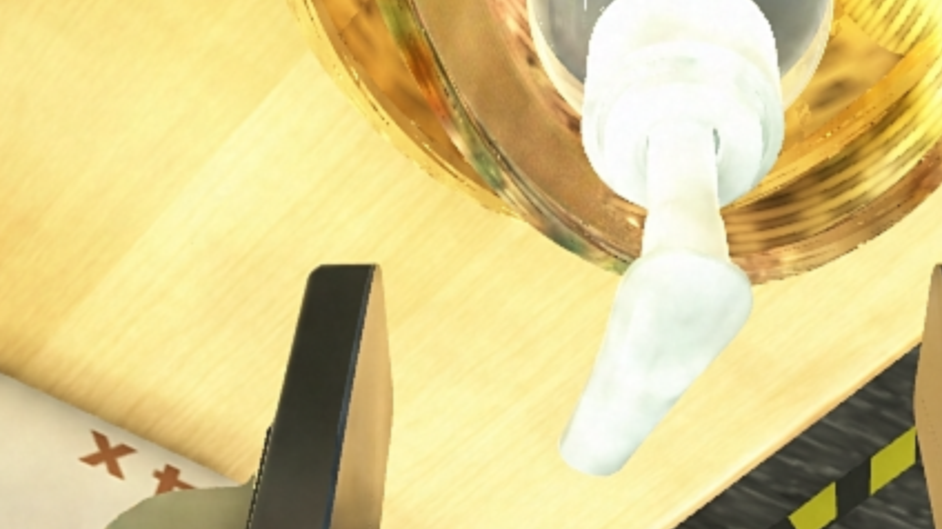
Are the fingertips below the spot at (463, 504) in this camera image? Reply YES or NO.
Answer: NO
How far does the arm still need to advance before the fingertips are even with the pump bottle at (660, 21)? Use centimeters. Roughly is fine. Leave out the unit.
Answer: 5
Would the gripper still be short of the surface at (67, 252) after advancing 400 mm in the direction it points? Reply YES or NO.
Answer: NO
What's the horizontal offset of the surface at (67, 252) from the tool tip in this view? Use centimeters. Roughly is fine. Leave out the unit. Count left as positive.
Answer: 17
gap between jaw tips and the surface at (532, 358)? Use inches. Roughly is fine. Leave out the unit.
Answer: 12
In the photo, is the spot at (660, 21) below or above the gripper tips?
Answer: above
